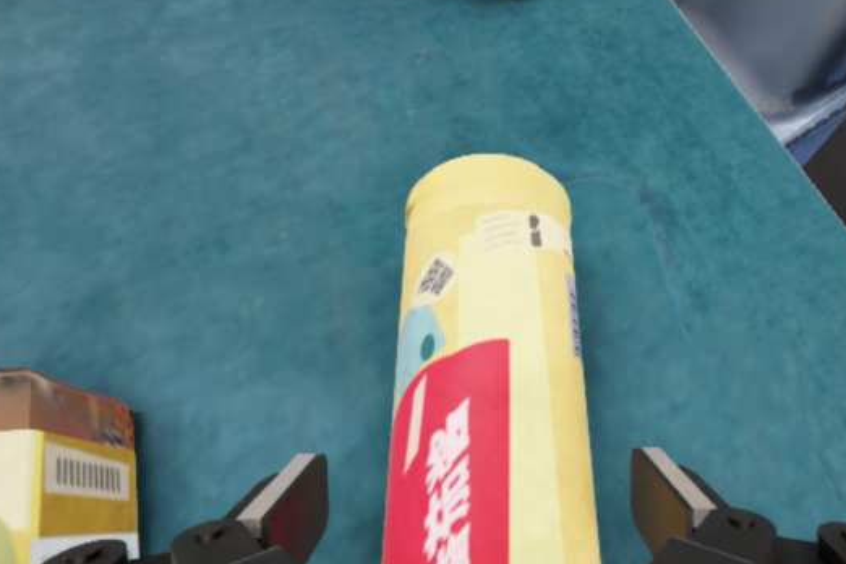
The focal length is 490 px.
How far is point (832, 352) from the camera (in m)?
0.194
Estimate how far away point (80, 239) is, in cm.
21.0
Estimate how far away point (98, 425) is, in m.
0.154
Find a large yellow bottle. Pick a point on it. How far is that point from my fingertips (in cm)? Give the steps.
Where the fingertips would meet: at (480, 476), depth ≈ 14.4 cm
Large yellow bottle: at (477, 493), depth ≈ 11.4 cm
Ahead = object depth − fingertip depth = 11.4 − 14.4 = -3.0 cm
Right of the fingertips ≈ 0.0 cm
Down from the fingertips ≈ -0.7 cm
Distance = √(ahead² + right² + down²) = √((-3.0)² + 0.0² + (-0.7)²) = 3.1 cm
